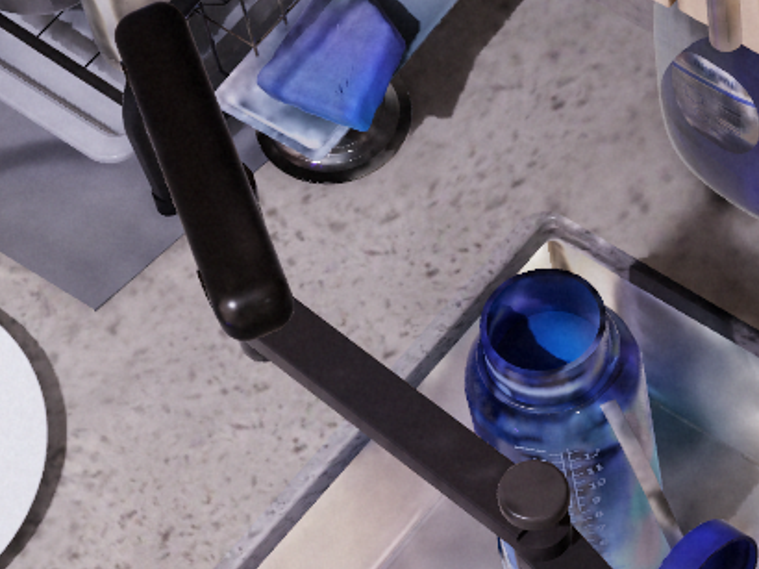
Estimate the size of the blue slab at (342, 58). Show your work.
True size ≈ 7.4 cm
Endpoints: (305, 111), (381, 6)
Size in the image = √((381 − 305)² + (111 − 6)²) = 130 px
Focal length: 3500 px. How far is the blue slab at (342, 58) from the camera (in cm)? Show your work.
Distance from the camera = focal length × true size / size in the image = 3500 × 7.4 / 130 = 199.2 cm
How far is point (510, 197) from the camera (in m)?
1.977
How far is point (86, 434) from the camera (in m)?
1.937
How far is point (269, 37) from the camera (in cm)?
196.9
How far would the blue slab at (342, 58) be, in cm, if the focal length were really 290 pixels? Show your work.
Distance from the camera = focal length × true size / size in the image = 290 × 7.4 / 130 = 16.5 cm
